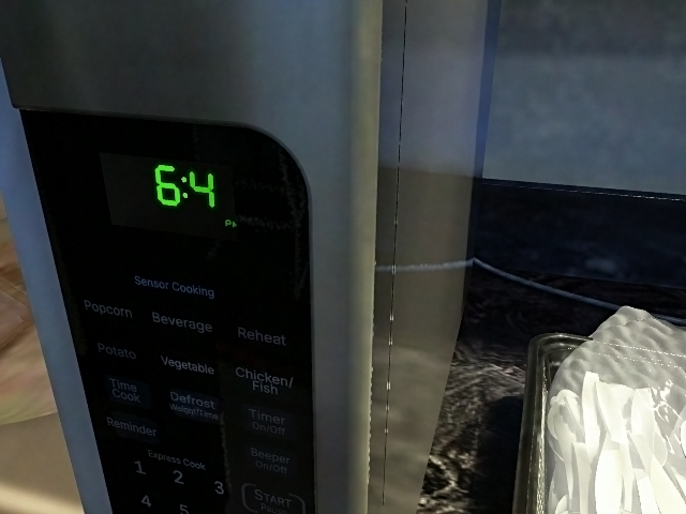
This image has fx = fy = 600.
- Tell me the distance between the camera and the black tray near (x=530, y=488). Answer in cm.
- 32.5 cm.
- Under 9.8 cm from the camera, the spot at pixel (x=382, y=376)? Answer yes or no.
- No.
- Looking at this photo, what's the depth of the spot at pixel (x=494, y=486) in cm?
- 41.9 cm.
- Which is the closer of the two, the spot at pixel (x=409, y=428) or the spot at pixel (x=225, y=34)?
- The spot at pixel (x=225, y=34).
